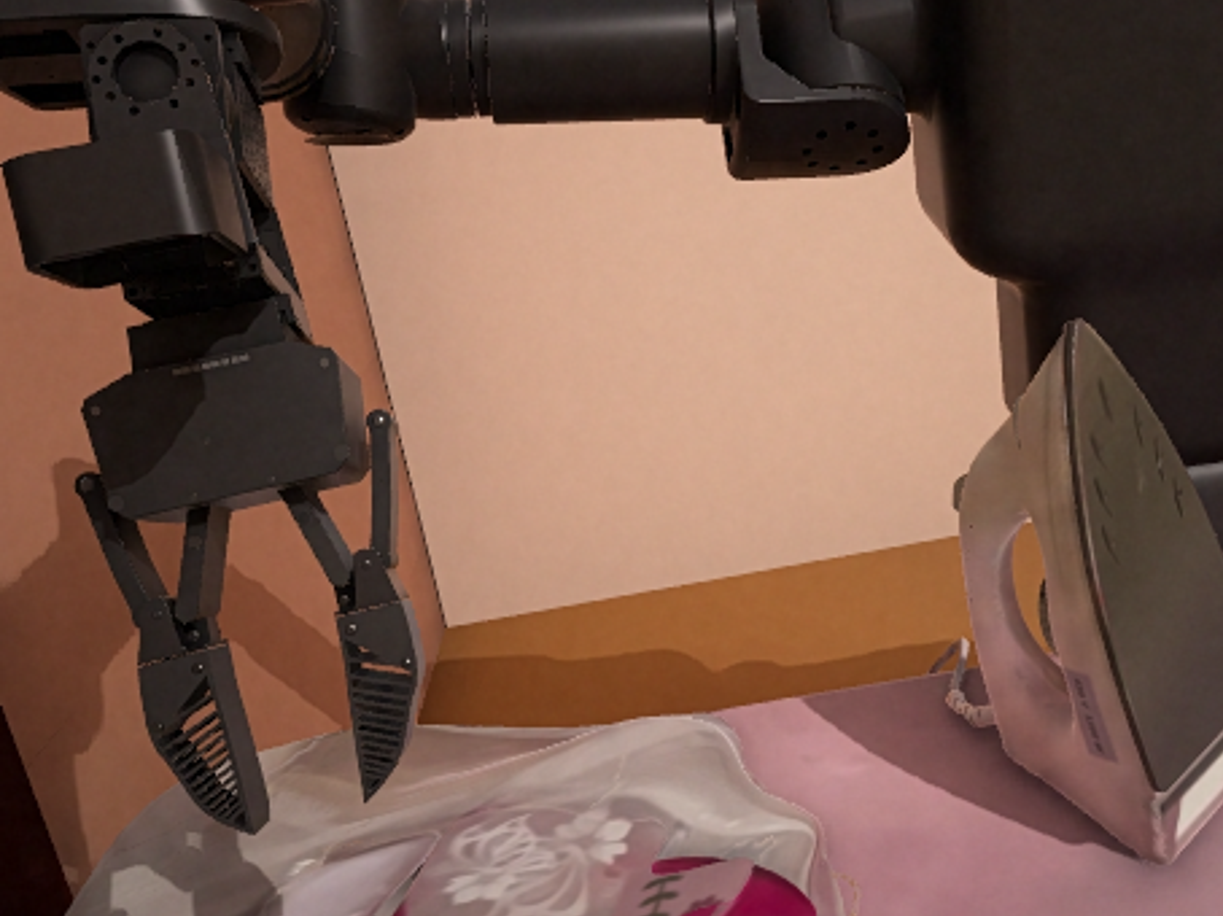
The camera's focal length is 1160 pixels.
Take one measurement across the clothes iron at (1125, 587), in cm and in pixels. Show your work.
Physical span ≈ 17.3 cm
Edges: (1004, 747), (1198, 493)
Span in the image = √((1198 − 1004)² + (747 − 493)²) = 320 px
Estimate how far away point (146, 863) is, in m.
0.642
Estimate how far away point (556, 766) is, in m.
0.628
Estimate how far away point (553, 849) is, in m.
0.571
